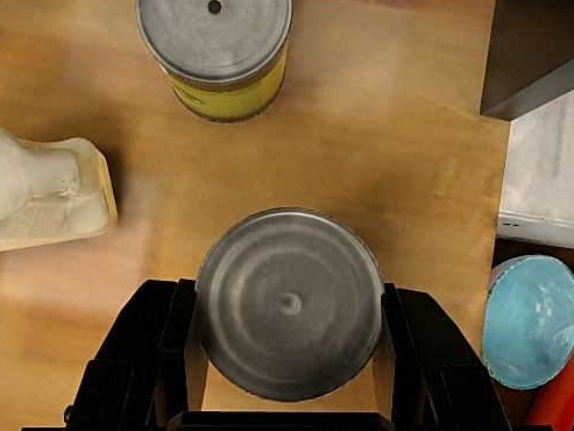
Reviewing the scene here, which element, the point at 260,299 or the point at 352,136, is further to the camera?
the point at 352,136

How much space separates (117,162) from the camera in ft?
0.763

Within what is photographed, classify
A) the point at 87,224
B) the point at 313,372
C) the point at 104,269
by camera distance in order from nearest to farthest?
the point at 313,372 → the point at 87,224 → the point at 104,269

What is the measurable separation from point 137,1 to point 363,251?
94 millimetres

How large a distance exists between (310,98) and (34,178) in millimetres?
108

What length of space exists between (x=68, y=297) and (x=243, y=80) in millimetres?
109

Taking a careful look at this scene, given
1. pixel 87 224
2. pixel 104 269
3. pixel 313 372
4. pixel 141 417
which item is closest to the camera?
pixel 141 417

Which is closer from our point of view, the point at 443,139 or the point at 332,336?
the point at 332,336

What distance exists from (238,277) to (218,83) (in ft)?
0.198

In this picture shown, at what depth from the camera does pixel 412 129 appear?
0.237 metres

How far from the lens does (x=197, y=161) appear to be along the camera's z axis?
0.767ft

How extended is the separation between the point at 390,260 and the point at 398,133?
0.156 ft

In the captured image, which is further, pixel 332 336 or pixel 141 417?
pixel 332 336

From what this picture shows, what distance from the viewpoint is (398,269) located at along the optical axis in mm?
235

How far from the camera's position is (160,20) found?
0.572 feet

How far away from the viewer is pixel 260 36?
175 millimetres

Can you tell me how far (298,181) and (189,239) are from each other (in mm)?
46

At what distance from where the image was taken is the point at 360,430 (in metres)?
0.078

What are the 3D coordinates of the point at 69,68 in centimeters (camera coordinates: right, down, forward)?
(-8.0, -5.4, 23.3)

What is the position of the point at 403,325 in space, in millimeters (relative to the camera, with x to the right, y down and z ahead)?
(24, 23, 129)

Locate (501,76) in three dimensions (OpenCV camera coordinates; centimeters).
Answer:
(7.5, -4.8, 22.0)

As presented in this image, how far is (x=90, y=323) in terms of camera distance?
0.230 m

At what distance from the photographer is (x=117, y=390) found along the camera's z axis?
0.111 metres
